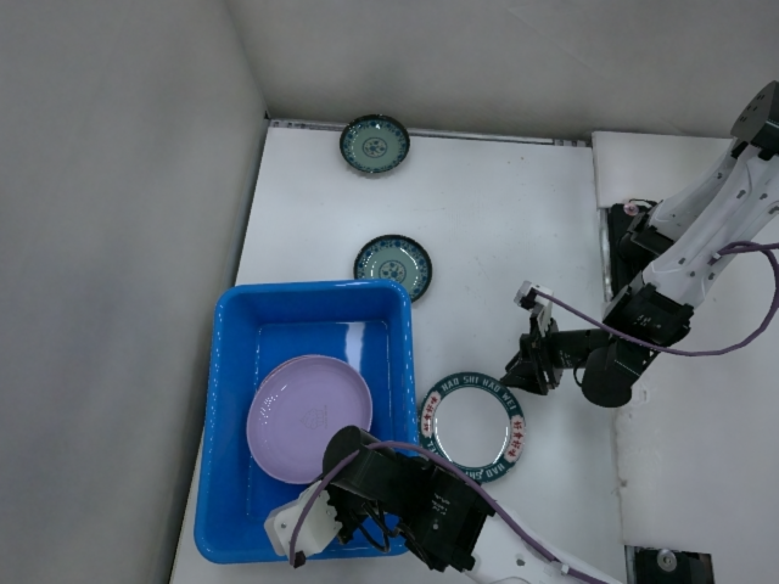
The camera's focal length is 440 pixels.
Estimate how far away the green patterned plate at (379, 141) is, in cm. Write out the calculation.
Actual size ≈ 15.0 cm
Edge pixels: (339, 143), (410, 143)
Size in pixels = 410 - 339 = 71 px
Depth = focal length · actual size / size in pixels = 440 · 15.0 / 71 = 93.0 cm
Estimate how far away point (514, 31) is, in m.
0.771
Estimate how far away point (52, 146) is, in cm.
42.9
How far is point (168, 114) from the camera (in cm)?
62.1
